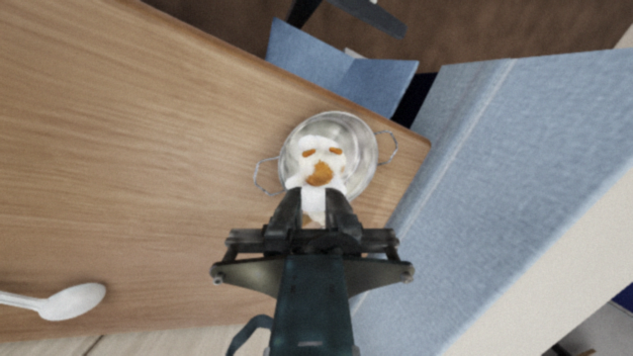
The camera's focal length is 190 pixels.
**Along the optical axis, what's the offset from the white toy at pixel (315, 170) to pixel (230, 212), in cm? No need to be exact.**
8

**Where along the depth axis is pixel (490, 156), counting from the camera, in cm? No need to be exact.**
19

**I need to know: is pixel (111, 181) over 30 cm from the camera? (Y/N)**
N

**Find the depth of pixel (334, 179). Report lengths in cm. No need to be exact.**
14

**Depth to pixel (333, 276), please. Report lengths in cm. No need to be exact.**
8

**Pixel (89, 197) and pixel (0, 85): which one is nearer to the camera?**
pixel (0, 85)

